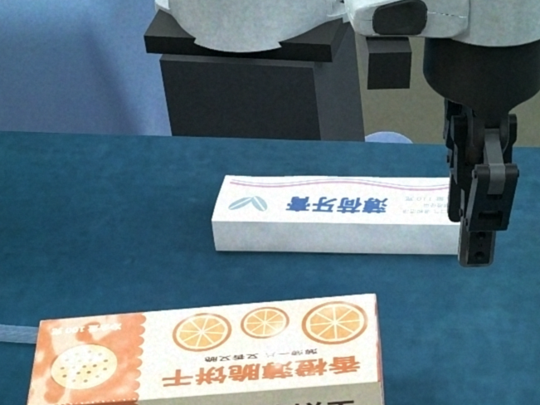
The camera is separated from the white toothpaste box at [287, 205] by 5.0 feet.
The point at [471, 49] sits 3.9 feet from the camera.
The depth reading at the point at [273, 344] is 4.3 feet.
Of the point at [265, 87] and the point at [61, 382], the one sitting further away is the point at [265, 87].
